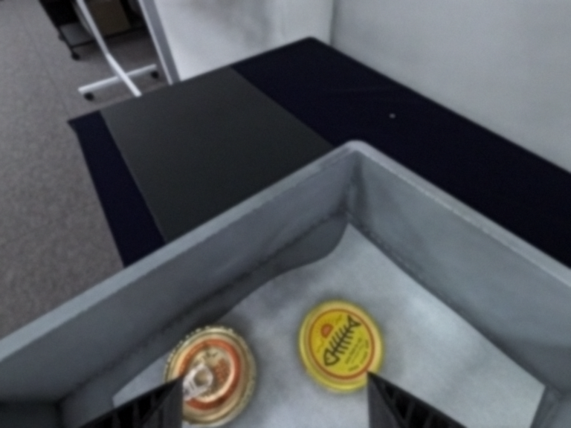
The range from the camera to the round yellow can at 347,348 is 24.4 cm.
Comparing point 331,392 with point 244,79, the object at greater depth is point 244,79.
A string stretched from the round yellow can at 347,348 to point 9,277 would measure 148.3 cm.
In terms of distance to the camera, between point 116,209 and point 277,324 the larger belongs to point 116,209.
Point 9,277 lies at roughly 113.6 cm from the camera.
Measured in 3D, the distance from point 217,172 to point 116,209 is 15.2 cm.
